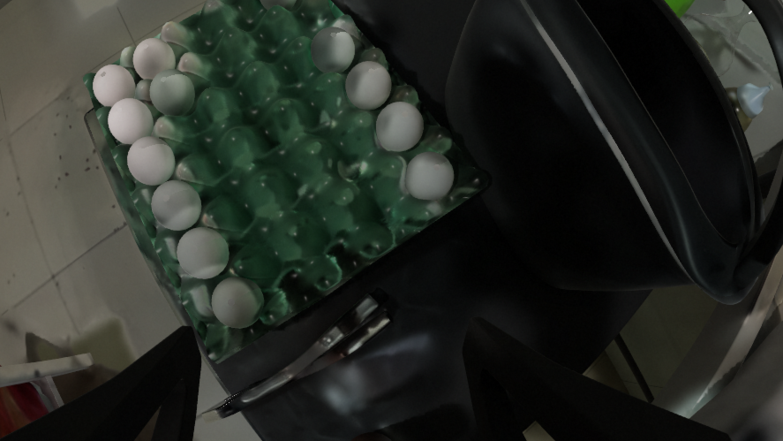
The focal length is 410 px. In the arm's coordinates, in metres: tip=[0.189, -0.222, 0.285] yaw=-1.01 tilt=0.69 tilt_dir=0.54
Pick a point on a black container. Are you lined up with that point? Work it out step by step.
Black container: pixel (570, 71)
Going straight down, the gripper lands at: (323, 311)
Error right in the image ≈ 0.167 m
Error up in the image ≈ 0.145 m
Image right, in the arm's axes = (cos(yaw), sin(yaw)) = (cos(-1.01), sin(-1.01)) = (0.532, -0.847)
Image up, in the arm's axes = (-sin(yaw), cos(yaw)) = (0.847, 0.532)
Move = error right × image right + error up × image up = 0.167 × (0.532, -0.847) + 0.145 × (0.847, 0.532) = (0.212, -0.064) m
New position = tip + move = (0.189, -0.222) + (0.212, -0.064) = (0.401, -0.286) m
Distance to move = √(0.212² + (-0.064)²) = 0.221 m
Lined up (within 0.02 m)? 0.221 ≥ 0.02, so no
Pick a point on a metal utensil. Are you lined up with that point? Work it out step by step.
Metal utensil: pixel (269, 387)
Going straight down, the gripper lands at: (323, 311)
Error right in the image ≈ -0.054 m
Error up in the image ≈ -0.073 m
Image right, in the arm's axes = (cos(yaw), sin(yaw)) = (cos(-1.01), sin(-1.01)) = (0.532, -0.847)
Image up, in the arm's axes = (-sin(yaw), cos(yaw)) = (0.847, 0.532)
Move = error right × image right + error up × image up = -0.054 × (0.532, -0.847) + (-0.073) × (0.847, 0.532) = (-0.091, 0.007) m
New position = tip + move = (0.189, -0.222) + (-0.091, 0.007) = (0.098, -0.215) m
Distance to move = √((-0.091)² + 0.007²) = 0.091 m
Lined up (within 0.02 m)? 0.091 ≥ 0.02, so no
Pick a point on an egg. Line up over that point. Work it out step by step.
Egg: pixel (146, 164)
Going straight down, the gripper lands at: (323, 311)
Error right in the image ≈ -0.146 m
Error up in the image ≈ 0.123 m
Image right, in the arm's axes = (cos(yaw), sin(yaw)) = (cos(-1.01), sin(-1.01)) = (0.532, -0.847)
Image up, in the arm's axes = (-sin(yaw), cos(yaw)) = (0.847, 0.532)
Move = error right × image right + error up × image up = -0.146 × (0.532, -0.847) + 0.123 × (0.847, 0.532) = (0.027, 0.189) m
New position = tip + move = (0.189, -0.222) + (0.027, 0.189) = (0.216, -0.033) m
Distance to move = √(0.027² + 0.189²) = 0.191 m
Already lined up (within 0.02 m)? 0.191 ≥ 0.02, so no
